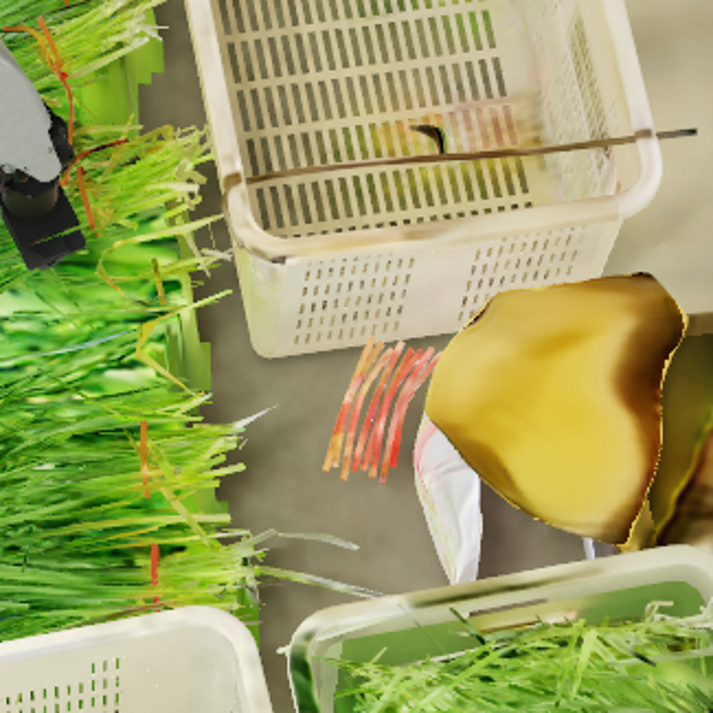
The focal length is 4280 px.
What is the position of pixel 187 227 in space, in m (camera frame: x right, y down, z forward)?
(-0.182, -0.139, 4.610)

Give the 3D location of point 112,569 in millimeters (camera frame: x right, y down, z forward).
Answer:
(-258, 225, 4527)

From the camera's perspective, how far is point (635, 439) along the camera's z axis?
4.560 metres

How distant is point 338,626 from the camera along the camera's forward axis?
434.0cm

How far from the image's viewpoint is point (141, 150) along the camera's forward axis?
468.5 centimetres

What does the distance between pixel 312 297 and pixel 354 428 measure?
0.511 feet

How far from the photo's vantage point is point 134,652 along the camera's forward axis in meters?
4.378

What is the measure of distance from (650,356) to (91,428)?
60.3 cm

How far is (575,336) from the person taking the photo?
459.6 cm

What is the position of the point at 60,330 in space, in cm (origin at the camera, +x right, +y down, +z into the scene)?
(-32.1, -2.9, 463.8)

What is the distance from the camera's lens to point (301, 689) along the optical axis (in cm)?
430.3

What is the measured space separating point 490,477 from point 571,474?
86 millimetres

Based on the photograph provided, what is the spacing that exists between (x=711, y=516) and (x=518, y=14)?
0.789 metres

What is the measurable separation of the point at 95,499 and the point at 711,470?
0.656 metres

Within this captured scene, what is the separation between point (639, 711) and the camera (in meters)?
4.248

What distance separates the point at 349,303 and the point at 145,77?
0.429m

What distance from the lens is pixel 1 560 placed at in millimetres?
4524

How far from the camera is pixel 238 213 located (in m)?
4.541
